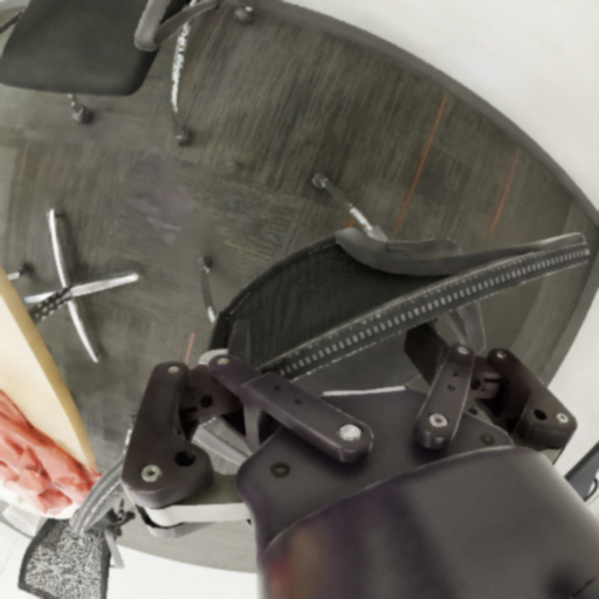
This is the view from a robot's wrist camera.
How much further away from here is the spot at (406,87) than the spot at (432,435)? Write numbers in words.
Eight hundred four millimetres.
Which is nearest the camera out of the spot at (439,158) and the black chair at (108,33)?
The black chair at (108,33).
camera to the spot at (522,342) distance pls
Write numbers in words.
One thousand three hundred thirty-six millimetres.
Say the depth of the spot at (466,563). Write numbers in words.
Twenty-three millimetres.
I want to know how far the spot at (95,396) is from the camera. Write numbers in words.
One thousand one hundred ninety-three millimetres.
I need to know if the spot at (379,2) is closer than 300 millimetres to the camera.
No.
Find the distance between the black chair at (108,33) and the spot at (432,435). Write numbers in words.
Seven hundred sixty-six millimetres.
